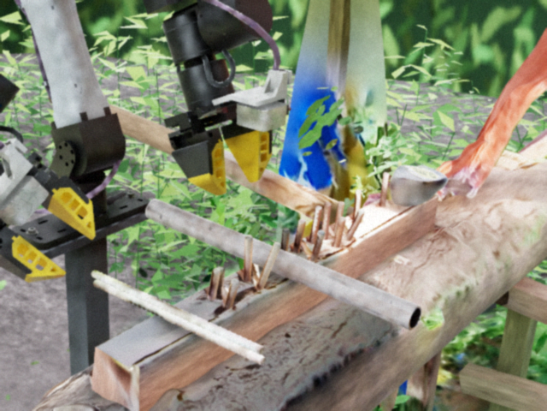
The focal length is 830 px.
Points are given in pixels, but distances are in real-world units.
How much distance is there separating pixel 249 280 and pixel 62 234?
30.7 cm

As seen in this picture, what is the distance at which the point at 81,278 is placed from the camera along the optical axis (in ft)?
3.83

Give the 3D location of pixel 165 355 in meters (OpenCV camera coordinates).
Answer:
(-0.103, 0.143, 0.788)

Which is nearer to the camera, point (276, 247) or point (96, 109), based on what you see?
point (276, 247)

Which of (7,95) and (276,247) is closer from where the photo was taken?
(7,95)

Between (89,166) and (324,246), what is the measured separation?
321mm

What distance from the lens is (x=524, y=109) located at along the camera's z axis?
122.8cm

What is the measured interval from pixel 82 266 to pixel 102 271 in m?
0.04

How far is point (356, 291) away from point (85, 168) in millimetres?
409

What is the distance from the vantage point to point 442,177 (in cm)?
116.3

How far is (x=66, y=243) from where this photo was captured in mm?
1091

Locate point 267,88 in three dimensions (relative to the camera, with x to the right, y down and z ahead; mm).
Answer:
(-6, -126, 894)

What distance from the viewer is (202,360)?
2.763 ft

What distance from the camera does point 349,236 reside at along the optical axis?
1.05m

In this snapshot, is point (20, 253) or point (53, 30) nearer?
point (20, 253)

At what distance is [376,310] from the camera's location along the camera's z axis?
0.86 metres

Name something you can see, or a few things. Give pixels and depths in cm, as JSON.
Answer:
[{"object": "pale cream rod", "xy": [101, 284], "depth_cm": 89.1}, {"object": "long grey pipe", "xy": [342, 286], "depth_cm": 88.1}]

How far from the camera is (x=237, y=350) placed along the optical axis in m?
0.78
